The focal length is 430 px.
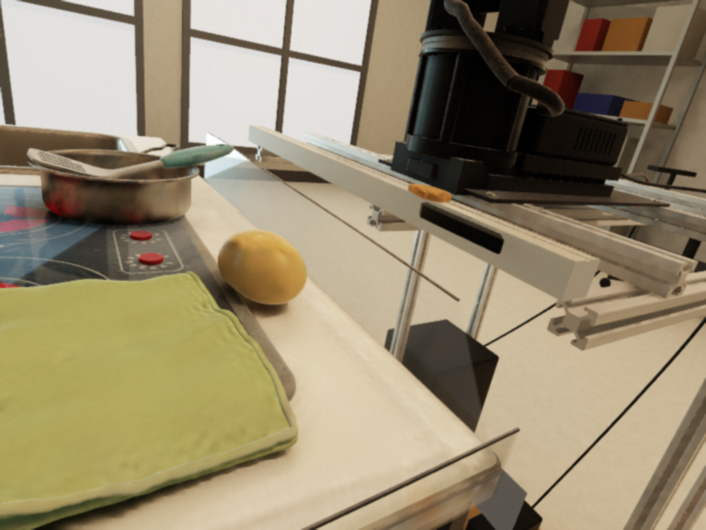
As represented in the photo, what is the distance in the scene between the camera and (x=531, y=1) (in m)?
0.28

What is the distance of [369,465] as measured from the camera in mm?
126

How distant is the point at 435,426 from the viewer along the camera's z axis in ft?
0.48

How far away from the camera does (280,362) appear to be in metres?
0.16

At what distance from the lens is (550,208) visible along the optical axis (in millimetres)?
432

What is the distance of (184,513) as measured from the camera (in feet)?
0.34

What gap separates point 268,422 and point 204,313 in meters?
0.06

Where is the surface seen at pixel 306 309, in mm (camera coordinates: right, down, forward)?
(-23, 22, 210)

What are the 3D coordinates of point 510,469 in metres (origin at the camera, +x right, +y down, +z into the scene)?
(0.387, 0.502, 1.052)

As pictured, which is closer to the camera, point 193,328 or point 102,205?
point 193,328

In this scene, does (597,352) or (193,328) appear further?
(597,352)

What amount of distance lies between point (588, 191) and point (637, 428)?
1.24m

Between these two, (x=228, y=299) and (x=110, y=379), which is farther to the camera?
(x=228, y=299)

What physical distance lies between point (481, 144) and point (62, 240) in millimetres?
271

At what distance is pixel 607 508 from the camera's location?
0.99 m

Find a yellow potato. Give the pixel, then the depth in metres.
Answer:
(274,266), 0.189 metres

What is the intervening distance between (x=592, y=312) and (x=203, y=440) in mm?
170

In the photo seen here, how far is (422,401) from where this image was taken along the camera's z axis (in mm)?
158

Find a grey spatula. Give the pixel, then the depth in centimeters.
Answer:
(66, 164), 26.7 centimeters
